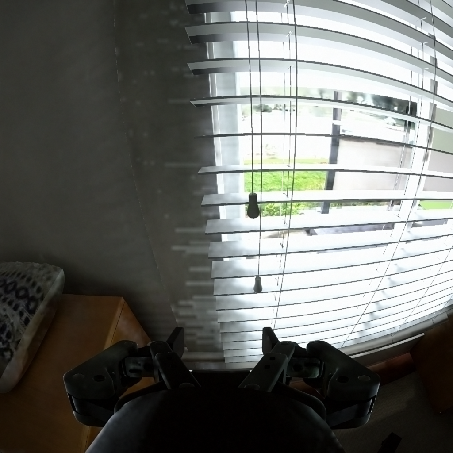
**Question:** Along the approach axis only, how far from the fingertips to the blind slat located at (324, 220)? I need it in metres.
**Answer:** 0.147 metres

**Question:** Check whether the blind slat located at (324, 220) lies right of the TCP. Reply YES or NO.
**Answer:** YES

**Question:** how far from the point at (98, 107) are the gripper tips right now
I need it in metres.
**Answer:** 0.390 metres

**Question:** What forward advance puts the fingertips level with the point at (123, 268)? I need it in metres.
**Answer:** 0.341 metres

